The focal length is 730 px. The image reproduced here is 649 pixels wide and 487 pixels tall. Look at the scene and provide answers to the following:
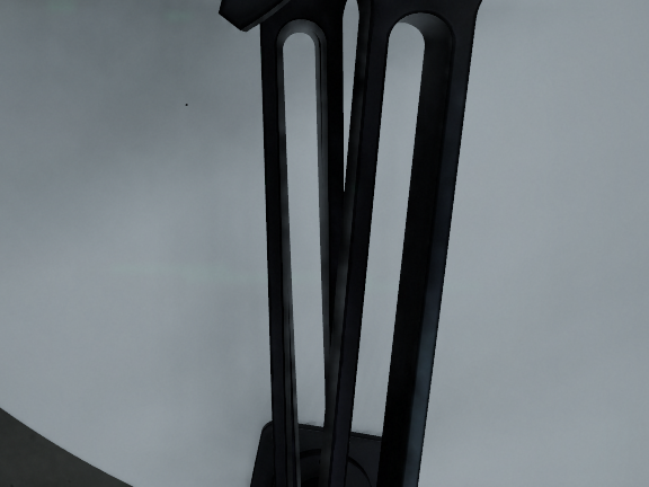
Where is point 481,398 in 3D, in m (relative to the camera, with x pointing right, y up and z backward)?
(0.086, -0.085, -0.402)

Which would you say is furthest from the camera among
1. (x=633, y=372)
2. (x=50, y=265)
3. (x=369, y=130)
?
(x=633, y=372)

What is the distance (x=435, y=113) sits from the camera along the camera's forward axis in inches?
5.06

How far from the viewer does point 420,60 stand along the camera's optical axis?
0.36 metres

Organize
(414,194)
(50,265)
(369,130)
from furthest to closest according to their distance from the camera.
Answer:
(50,265) > (414,194) > (369,130)

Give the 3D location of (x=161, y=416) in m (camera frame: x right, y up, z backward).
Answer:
(-0.090, -0.096, -0.400)

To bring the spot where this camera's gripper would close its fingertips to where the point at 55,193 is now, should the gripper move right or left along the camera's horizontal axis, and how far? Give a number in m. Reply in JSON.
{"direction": "left", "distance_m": 0.145}

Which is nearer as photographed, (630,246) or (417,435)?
(417,435)

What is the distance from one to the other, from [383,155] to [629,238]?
13.6 centimetres

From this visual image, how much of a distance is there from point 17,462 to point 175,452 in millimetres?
911

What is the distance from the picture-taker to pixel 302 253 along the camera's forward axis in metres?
0.38

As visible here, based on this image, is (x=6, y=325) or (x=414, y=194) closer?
(x=414, y=194)

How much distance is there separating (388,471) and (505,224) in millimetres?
248

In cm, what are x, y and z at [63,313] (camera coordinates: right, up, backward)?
(-13.9, -3.8, -38.4)

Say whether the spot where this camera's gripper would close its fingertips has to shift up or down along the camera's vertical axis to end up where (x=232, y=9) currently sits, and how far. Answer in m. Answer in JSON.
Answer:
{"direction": "up", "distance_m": 0.059}

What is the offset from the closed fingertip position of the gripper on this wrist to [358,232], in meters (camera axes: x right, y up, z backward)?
(-0.002, 0.021, -0.055)

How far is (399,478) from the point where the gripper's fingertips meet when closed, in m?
0.07

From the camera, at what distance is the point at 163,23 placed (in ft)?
1.15

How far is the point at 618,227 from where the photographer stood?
1.251ft

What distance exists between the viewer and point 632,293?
15.37 inches

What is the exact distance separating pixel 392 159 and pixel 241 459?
0.19m

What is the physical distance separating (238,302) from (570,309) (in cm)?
17.7

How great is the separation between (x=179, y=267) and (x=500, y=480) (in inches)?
8.54

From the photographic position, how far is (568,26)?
356mm

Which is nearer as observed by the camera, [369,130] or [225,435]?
[369,130]

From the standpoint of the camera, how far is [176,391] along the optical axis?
0.40 metres

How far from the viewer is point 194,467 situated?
16.05 inches
